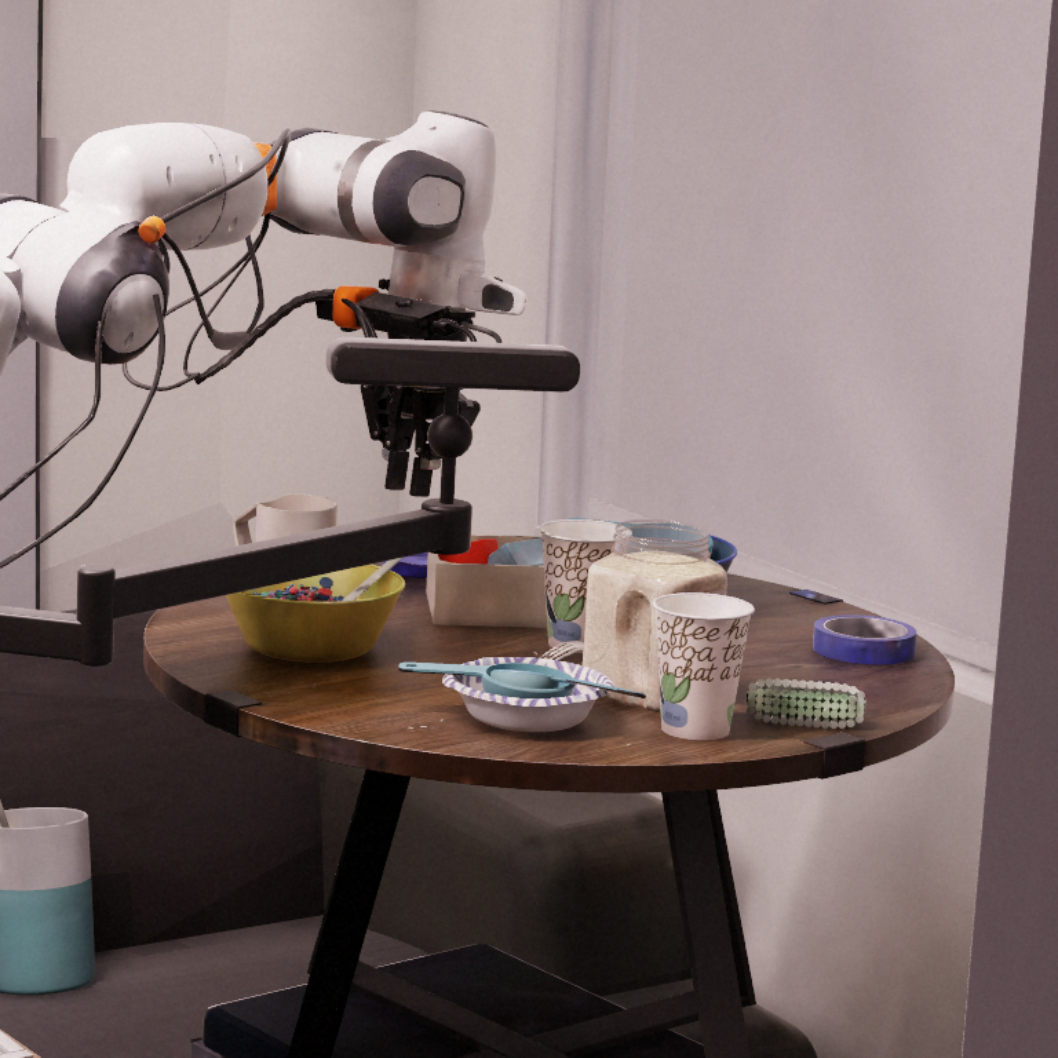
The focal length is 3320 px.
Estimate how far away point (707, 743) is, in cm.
287.4
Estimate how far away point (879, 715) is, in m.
2.981
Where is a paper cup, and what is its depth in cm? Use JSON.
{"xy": [692, 695], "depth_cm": 286.8}
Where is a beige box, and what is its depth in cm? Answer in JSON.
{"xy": [481, 606], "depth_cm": 322.7}
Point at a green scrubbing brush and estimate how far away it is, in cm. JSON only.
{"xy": [812, 704], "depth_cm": 293.1}
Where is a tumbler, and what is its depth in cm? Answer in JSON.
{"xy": [19, 897], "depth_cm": 403.5}
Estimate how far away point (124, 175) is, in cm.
277.5
